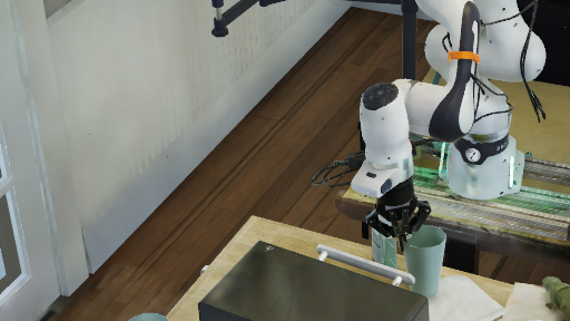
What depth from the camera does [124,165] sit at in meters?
4.24

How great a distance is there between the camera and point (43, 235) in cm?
392.7

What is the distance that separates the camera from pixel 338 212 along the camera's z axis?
4393 mm

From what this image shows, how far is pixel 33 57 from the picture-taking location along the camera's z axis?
364.6 centimetres

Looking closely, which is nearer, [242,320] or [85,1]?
[242,320]

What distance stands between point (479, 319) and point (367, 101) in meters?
0.51

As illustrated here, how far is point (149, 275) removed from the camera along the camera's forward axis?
415.5 centimetres

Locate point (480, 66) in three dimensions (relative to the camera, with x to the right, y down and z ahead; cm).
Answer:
(40.6, -19.6, 270.5)

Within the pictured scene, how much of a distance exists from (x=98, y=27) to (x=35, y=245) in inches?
26.91

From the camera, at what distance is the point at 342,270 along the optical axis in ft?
7.77

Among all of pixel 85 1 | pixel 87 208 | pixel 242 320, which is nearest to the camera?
pixel 242 320

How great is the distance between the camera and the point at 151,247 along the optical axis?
14.034 ft

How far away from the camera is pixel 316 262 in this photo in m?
2.39

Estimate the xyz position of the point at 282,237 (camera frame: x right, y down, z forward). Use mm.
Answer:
(-6, 166, 2794)

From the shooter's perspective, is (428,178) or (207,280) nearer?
(207,280)

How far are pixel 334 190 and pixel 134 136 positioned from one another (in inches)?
28.74

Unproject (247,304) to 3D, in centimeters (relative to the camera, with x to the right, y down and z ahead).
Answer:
(-6.6, 25.5, 230.1)

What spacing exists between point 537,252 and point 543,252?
15 millimetres

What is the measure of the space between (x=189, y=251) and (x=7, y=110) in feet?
2.92

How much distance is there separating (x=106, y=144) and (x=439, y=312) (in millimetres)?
1812

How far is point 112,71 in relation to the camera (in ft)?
13.32

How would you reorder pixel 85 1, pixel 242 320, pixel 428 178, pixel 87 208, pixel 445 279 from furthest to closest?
pixel 87 208 → pixel 85 1 → pixel 428 178 → pixel 445 279 → pixel 242 320

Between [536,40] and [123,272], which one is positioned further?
[123,272]
